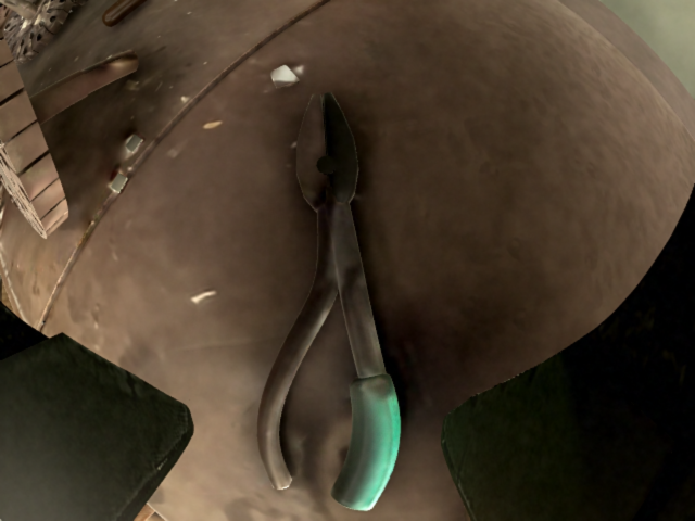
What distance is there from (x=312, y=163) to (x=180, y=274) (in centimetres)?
7.4

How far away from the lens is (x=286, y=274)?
121mm

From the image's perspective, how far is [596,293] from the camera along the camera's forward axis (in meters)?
0.118

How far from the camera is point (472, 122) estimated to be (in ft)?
0.430

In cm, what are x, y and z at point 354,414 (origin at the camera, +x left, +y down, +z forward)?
(-0.3, 5.6, 10.2)

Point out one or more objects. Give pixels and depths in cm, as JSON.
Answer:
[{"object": "pliers", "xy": [342, 252], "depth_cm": 11.1}, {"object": "small white scrap", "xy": [280, 76], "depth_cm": 13.2}]

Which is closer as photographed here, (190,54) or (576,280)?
(576,280)

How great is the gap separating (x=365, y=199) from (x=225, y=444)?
0.122m

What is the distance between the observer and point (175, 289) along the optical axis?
120mm

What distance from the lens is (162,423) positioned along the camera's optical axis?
63mm

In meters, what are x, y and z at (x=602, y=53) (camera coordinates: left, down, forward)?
(-0.204, -0.166, 0.145)

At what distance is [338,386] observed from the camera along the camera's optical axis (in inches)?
4.49

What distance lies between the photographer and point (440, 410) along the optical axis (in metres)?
0.112

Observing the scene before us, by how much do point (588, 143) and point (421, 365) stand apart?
6.12 inches

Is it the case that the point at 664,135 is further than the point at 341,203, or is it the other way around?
the point at 664,135

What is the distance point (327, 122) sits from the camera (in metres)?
0.119

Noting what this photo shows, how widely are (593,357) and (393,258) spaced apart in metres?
0.095
